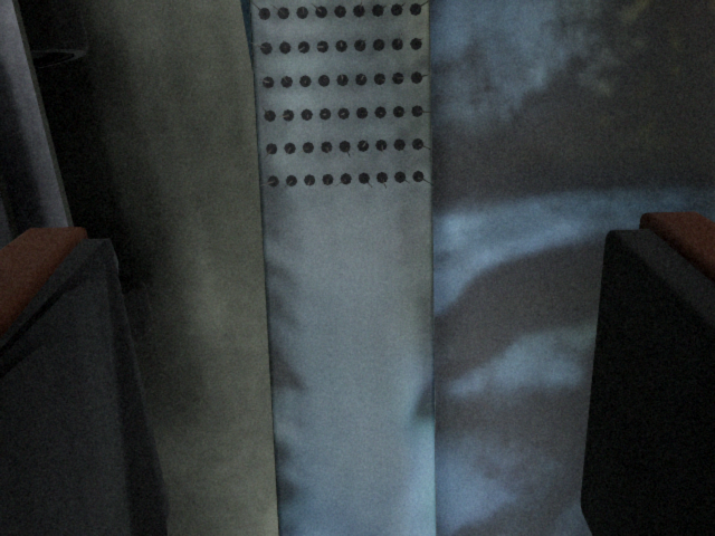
Comparing the surface at (541, 439) and the surface at (175, 299), the more distant object is the surface at (175, 299).
When the surface at (317, 498) and the surface at (244, 171) are compared by distance to the camera, the closer is the surface at (317, 498).
The surface at (547, 341) lies at roughly 13.6 cm from the camera.
The camera's distance to the surface at (305, 374) comes out to 12.8 cm.
The surface at (219, 377) has a depth from the camera of 86.8 cm.
The distance from the surface at (219, 377) to the surface at (541, 439) is 75.5 cm.
